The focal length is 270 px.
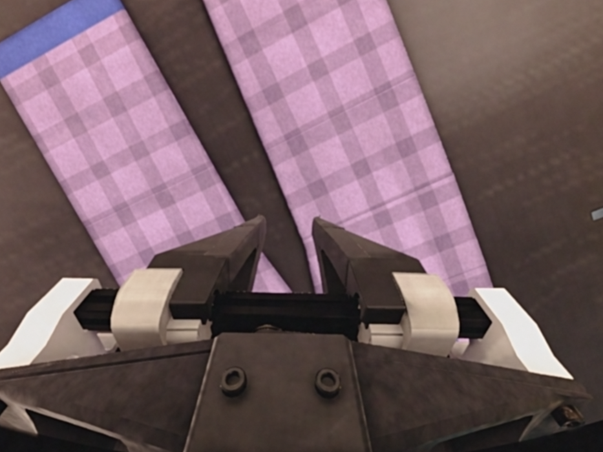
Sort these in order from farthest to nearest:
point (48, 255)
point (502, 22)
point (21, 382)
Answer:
point (48, 255) → point (502, 22) → point (21, 382)

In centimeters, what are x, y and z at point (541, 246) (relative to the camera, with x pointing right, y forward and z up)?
(20.9, 24.4, -1.8)

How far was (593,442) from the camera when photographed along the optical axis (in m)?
0.012

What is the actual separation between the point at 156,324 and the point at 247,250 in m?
0.054

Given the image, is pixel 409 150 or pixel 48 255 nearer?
pixel 409 150

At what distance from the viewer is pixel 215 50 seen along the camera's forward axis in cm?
21.5

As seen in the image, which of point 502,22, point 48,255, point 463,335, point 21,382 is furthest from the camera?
point 48,255

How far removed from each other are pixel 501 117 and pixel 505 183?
0.055 meters

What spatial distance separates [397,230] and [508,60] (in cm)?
15.7

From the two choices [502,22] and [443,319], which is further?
[502,22]

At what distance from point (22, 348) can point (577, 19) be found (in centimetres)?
36.8

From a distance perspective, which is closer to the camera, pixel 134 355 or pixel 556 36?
pixel 134 355

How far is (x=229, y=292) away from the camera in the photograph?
0.300 feet

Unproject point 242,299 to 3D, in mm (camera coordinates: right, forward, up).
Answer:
(-20, 90, -25)

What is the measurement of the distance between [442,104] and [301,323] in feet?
0.714

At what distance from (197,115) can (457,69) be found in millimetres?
214

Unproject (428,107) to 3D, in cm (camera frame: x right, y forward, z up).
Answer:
(10.3, 22.2, 9.7)

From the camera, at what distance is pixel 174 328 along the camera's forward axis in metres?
0.076

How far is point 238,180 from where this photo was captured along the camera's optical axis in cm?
23.5

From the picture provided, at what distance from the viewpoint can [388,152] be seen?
8.83 inches

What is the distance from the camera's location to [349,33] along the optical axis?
20.7cm

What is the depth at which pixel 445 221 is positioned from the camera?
9.25 inches

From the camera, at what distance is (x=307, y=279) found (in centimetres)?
25.2
